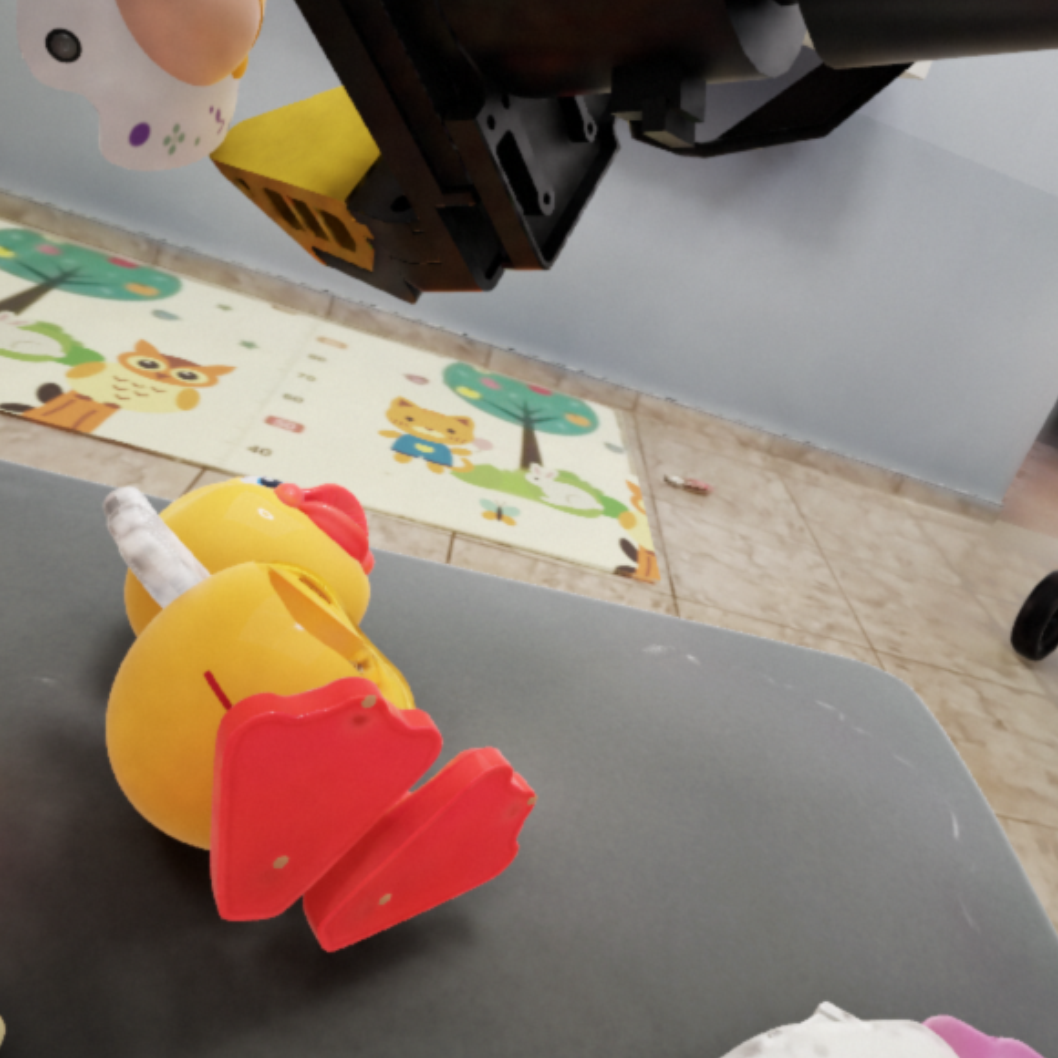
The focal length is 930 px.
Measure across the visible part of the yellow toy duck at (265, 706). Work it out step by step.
True size ≈ 9.2 cm
Edge pixels: (124, 792), (371, 643)
Apparent size = √((371 − 124)² + (792 − 643)²) = 288 px
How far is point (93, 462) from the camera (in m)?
1.24
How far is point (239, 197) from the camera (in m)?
1.95
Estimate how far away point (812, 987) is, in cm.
33.5
